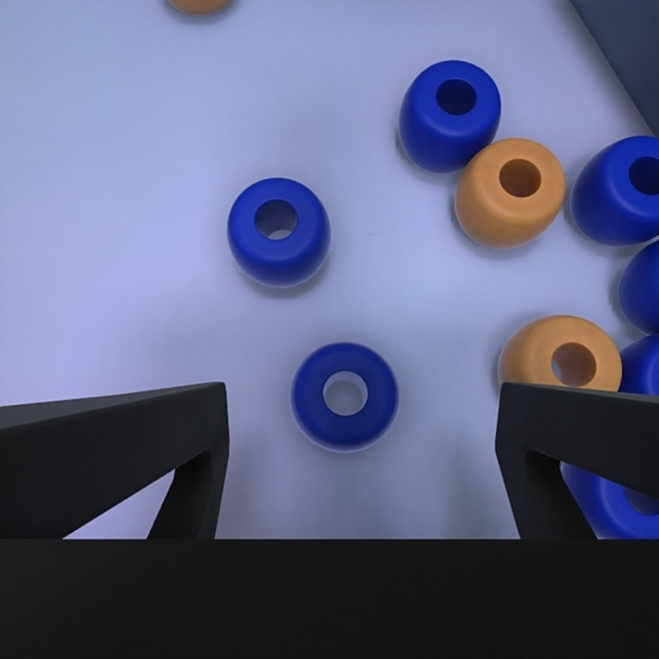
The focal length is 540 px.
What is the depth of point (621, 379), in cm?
13.8
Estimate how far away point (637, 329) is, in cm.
15.2
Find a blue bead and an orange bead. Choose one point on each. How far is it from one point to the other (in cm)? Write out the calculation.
Blue bead: at (319, 365), depth ≈ 13.2 cm
Orange bead: at (488, 203), depth ≈ 14.1 cm
Offset in the image plane ≈ 6.0 cm
Depth offset = 14.1 - 13.2 = 0.9 cm
Total distance = √(offset in the image plane² + depth offset²) = √(6.0² + 0.9²) = 6.1 cm
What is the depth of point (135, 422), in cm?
5.7
